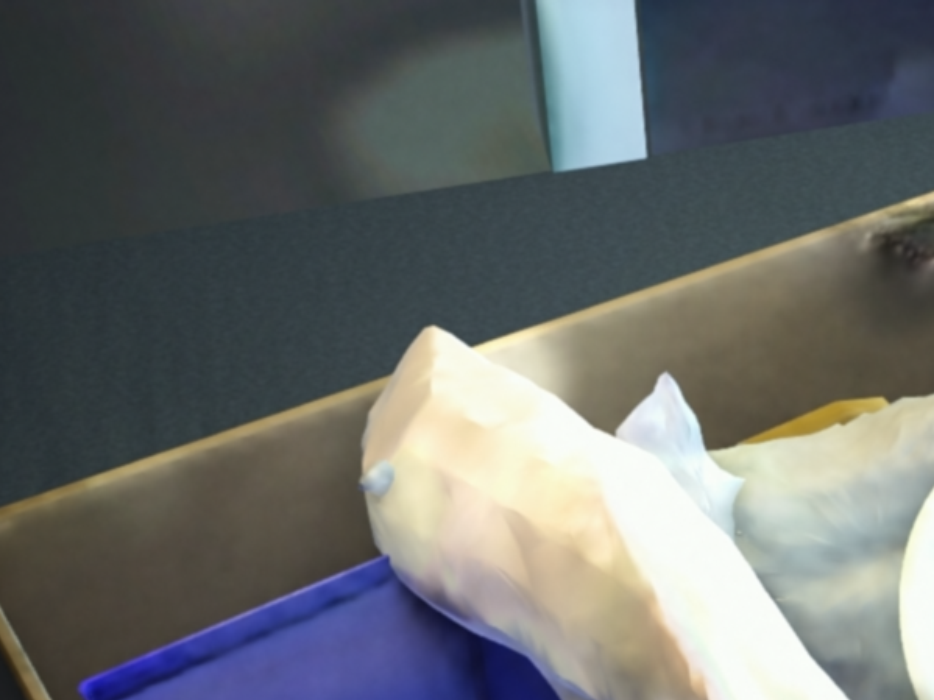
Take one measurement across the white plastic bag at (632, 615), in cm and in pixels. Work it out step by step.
True size: about 7.9 cm
Endpoints: (560, 698), (714, 523)
Apparent size = sqrt((714 - 560)^2 + (698 - 523)^2) = 233 px
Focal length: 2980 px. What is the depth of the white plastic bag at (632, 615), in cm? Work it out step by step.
Distance = focal length * true size / apparent size = 2980 * 7.9 / 233 = 101.0 cm
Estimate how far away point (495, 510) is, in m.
1.019
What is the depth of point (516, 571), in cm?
100.7
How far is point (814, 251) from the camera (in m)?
1.232
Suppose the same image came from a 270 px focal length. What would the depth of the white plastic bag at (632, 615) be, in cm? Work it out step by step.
Distance = focal length * true size / apparent size = 270 * 7.9 / 233 = 9.2 cm
